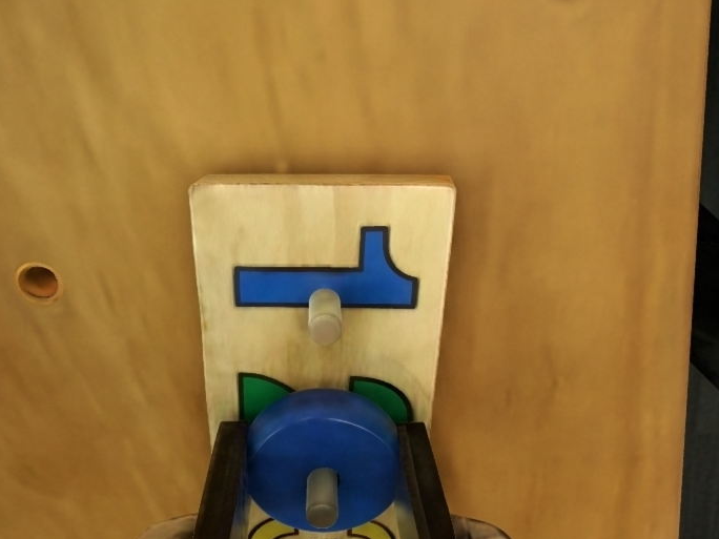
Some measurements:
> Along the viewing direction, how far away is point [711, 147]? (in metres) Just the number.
0.958
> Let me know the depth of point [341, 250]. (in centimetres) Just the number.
11.9
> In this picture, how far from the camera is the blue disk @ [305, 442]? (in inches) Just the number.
4.9
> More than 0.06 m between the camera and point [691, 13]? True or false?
true
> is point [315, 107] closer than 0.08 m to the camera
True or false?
false
